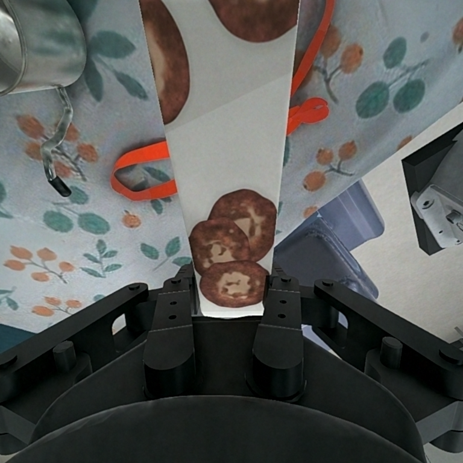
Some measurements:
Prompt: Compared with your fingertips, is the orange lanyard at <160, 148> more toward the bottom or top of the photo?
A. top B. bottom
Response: A

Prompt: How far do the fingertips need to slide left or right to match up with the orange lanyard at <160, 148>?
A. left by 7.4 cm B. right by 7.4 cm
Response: A

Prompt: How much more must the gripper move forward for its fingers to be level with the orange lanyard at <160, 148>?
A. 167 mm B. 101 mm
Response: B

